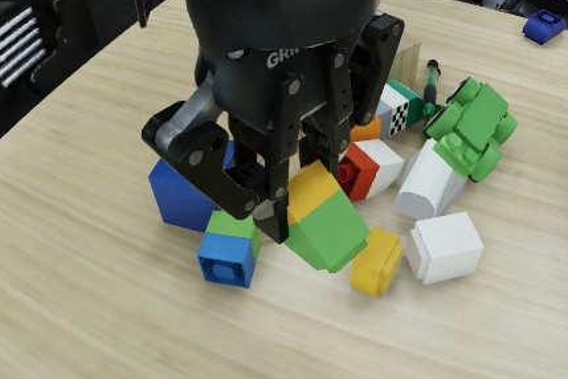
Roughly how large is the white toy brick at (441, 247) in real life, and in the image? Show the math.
Physical size ~ 5.3 cm
Edges: (406, 256), (480, 239)
Size in pixels = sqrt((480 - 406)**2 + (256 - 239)**2) = 76 px
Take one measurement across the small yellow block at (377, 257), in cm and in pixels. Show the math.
Physical size ~ 4.5 cm
Edges: (363, 292), (389, 232)
Size in pixels = sqrt((389 - 363)**2 + (292 - 232)**2) = 65 px
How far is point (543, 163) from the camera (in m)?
0.428
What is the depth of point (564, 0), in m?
0.746
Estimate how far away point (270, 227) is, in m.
0.262
